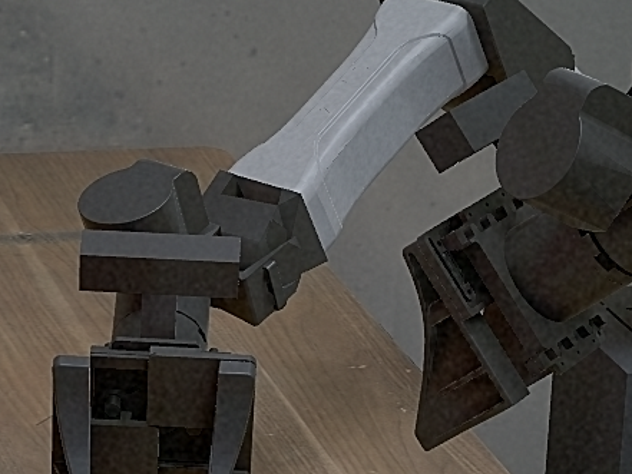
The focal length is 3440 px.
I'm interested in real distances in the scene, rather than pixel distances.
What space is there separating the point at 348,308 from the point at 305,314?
0.117 ft

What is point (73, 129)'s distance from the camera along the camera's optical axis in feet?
9.38

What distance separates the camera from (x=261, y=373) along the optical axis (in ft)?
7.80

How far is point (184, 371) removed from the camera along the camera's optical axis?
1.94 metres

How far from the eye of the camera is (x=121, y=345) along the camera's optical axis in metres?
1.95

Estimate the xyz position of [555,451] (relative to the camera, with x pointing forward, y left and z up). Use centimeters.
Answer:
(256.2, -17.8, -16.0)

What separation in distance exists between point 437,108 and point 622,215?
418mm

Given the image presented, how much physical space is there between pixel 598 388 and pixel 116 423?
59.7cm

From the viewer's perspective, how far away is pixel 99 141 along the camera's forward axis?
9.409 feet

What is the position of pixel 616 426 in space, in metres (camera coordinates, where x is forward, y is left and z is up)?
(2.441, -0.213, -0.134)

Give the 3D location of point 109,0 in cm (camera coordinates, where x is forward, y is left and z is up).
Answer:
(283.3, 17.0, 19.4)

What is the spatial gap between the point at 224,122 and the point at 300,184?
2.689 ft

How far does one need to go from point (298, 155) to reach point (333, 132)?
1.07 inches

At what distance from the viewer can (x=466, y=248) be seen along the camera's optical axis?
1.80m

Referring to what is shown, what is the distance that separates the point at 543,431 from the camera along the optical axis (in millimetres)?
3063

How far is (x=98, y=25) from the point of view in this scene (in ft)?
9.31

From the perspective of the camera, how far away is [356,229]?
116.34 inches
